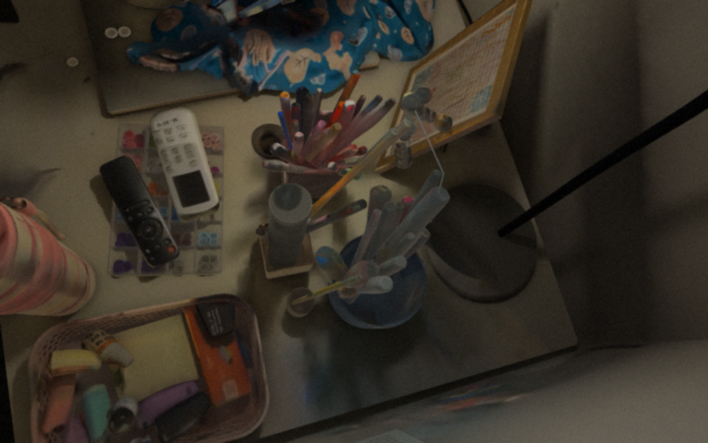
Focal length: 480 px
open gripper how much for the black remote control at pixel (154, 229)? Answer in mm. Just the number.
39
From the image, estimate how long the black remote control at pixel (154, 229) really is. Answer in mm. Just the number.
141
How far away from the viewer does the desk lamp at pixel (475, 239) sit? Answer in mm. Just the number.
650
